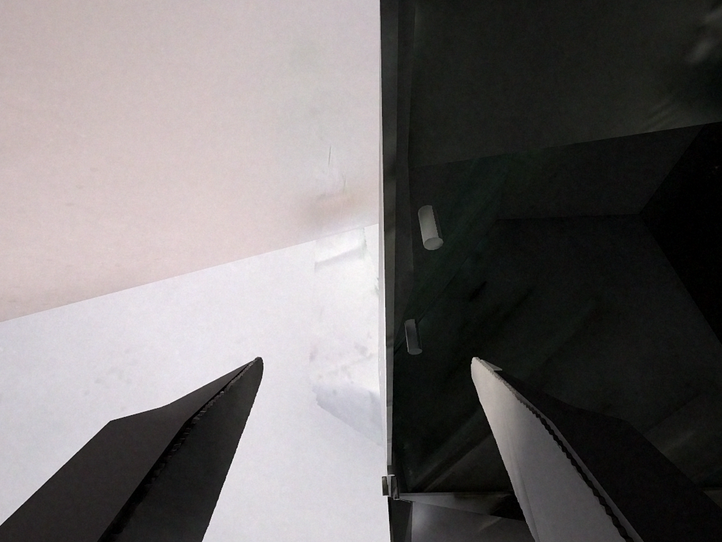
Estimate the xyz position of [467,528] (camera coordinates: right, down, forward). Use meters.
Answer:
(0.131, 0.313, 0.457)

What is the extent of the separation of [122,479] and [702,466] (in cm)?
58.9

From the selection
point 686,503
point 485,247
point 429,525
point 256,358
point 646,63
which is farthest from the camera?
point 485,247

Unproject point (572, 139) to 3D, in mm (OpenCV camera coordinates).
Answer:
(118, -73, 206)

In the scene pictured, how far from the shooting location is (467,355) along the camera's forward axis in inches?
19.06

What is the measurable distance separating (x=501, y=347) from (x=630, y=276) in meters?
0.209

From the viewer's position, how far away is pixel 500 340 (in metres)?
0.487

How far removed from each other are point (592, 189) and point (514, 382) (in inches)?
21.46

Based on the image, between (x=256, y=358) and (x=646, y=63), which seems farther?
(x=646, y=63)

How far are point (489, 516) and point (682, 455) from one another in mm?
228

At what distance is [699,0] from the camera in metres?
0.155

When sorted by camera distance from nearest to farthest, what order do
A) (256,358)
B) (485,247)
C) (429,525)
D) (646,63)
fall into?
(256,358)
(646,63)
(429,525)
(485,247)

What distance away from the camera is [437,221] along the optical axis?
11.6 centimetres

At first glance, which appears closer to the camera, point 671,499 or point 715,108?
point 671,499

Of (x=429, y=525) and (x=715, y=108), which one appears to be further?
(x=429, y=525)

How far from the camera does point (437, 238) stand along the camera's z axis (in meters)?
0.112

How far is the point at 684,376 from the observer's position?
45.2 cm

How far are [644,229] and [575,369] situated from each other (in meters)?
0.246

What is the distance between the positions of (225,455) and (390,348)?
108 millimetres

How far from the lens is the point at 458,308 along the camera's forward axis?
510 mm

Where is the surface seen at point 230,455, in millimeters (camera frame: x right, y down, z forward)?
(-23, 33, 68)

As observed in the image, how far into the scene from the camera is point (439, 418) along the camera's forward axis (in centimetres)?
46.0

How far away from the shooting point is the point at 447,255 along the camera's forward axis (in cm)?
46.7
